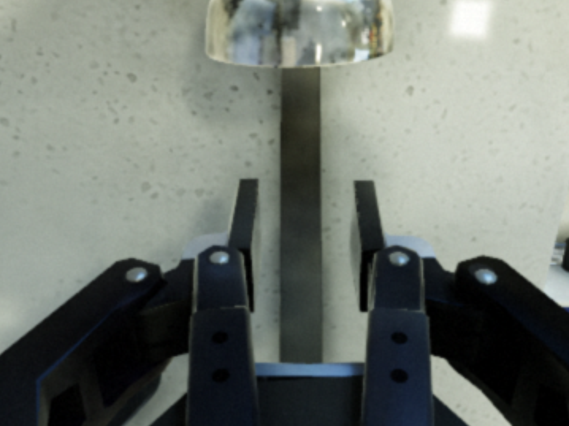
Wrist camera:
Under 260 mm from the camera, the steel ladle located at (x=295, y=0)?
yes

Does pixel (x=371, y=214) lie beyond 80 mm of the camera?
yes

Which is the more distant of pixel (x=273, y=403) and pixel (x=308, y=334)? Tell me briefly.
As for pixel (x=273, y=403) and pixel (x=308, y=334), the farther away is pixel (x=308, y=334).

